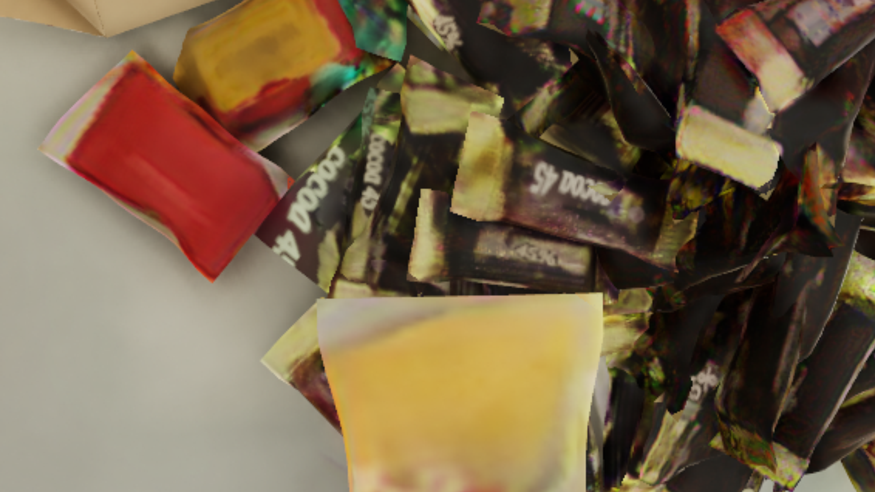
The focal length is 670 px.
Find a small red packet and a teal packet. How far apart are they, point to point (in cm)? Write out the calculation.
Small red packet: pixel (135, 143), depth ≈ 18.4 cm
Teal packet: pixel (387, 27), depth ≈ 18.8 cm
Difference in the image plane ≈ 7.7 cm
Depth difference = 18.8 − 18.4 = 0.4 cm
Straight-line distance = √(difference in the image plane² + depth difference²) = √(7.7² + 0.4²) = 7.7 cm
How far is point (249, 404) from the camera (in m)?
0.203
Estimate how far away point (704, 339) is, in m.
0.201
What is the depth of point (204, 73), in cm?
18.9
